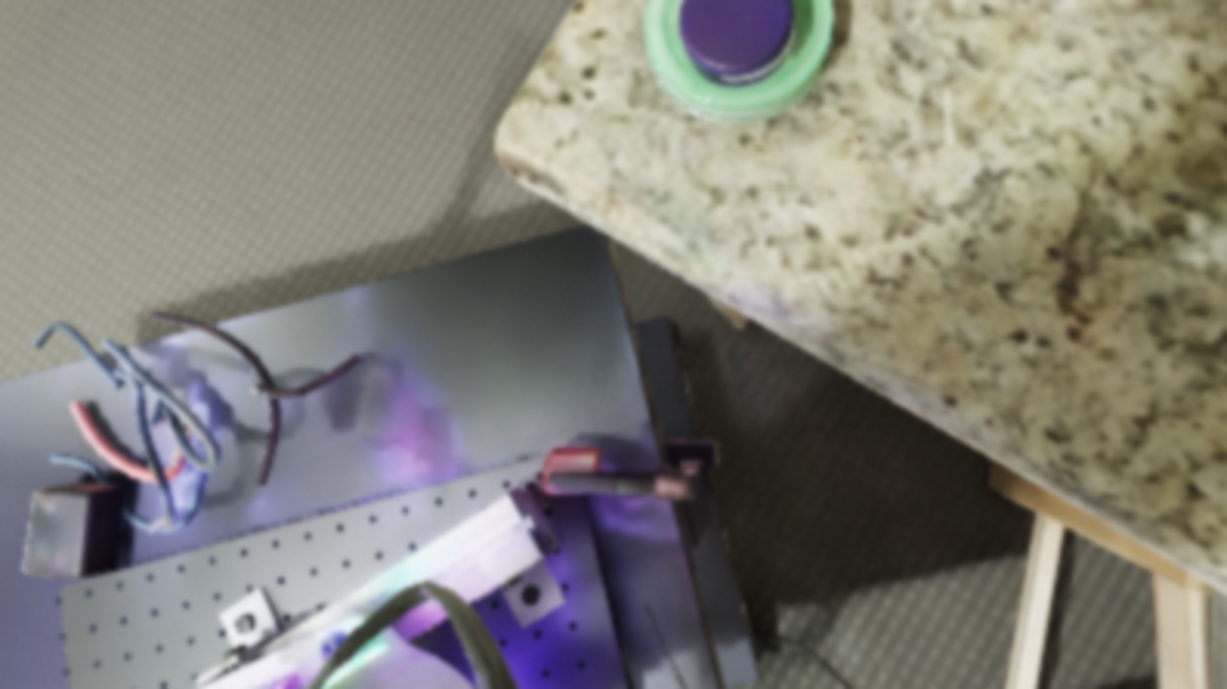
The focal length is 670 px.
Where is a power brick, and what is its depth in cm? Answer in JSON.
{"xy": [72, 517], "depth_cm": 48.5}
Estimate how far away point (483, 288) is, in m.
0.502
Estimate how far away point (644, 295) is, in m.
1.245
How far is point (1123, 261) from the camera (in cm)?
23.2
